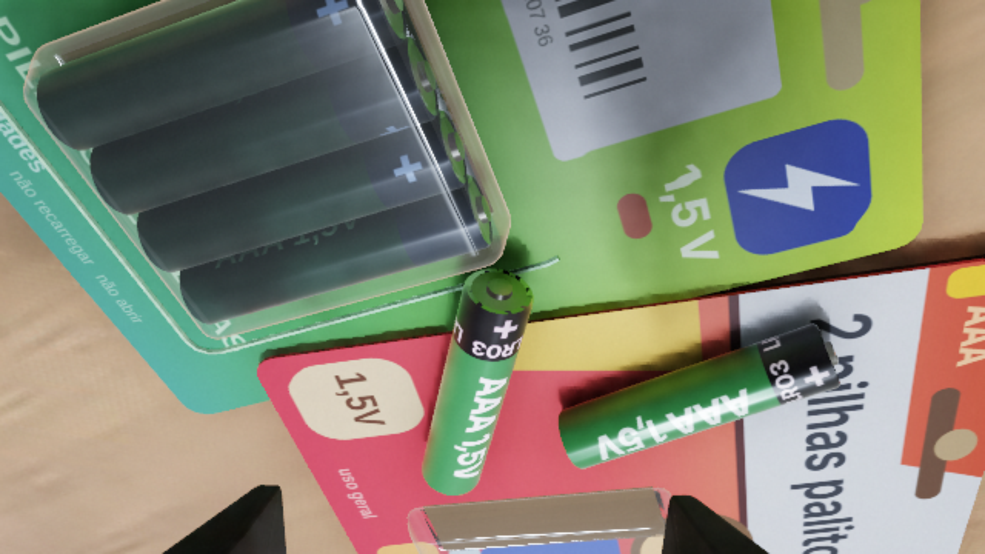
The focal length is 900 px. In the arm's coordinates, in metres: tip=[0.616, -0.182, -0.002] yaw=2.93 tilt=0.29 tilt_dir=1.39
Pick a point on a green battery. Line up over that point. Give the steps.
Green battery: at (488, 367)
Going straight down, the gripper lands at: (476, 388)
Gap right in the picture ≈ 0.001 m
Gap up in the picture ≈ 0.005 m
Picture right, in the arm's axes = (cos(yaw), sin(yaw)) = (cos(2.93), sin(2.93)) = (-0.978, 0.210)
Picture up, in the arm's axes = (-sin(yaw), cos(yaw)) = (-0.210, -0.978)
Move = gap right · picture right + gap up · picture up = 0.001 · (-0.978, 0.210) + 0.005 · (-0.210, -0.978) = (-0.002, -0.005) m
Goal = tip + move = (0.616, -0.182) + (-0.002, -0.005) = (0.614, -0.187) m
Length of the move = √((-0.002)² + (-0.005)²) = 0.005 m
Lined up already (within 0.02 m)? 0.005 < 0.02, so yes
